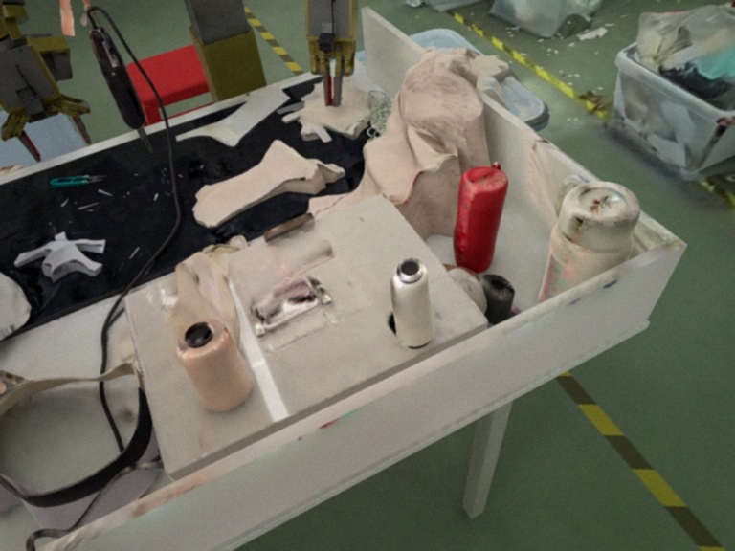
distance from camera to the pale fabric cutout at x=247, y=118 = 1.162 metres
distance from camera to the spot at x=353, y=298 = 0.685 metres
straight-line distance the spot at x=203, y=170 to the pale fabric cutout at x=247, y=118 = 0.179 metres
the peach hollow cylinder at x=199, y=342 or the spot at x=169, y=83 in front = The peach hollow cylinder at x=199, y=342
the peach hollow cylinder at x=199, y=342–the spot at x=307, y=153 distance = 0.621 metres
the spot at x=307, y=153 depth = 1.068 metres
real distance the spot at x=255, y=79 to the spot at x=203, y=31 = 0.183 metres
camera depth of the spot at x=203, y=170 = 1.059 metres
